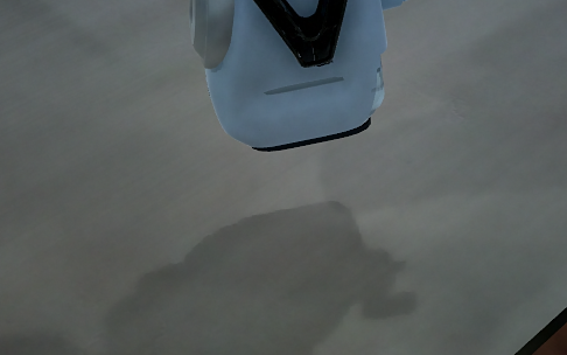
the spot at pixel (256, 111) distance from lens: 44.8 centimeters
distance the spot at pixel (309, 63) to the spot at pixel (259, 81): 2.4 centimeters
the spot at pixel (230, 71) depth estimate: 43.6 centimeters
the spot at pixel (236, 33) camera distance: 42.6 centimeters
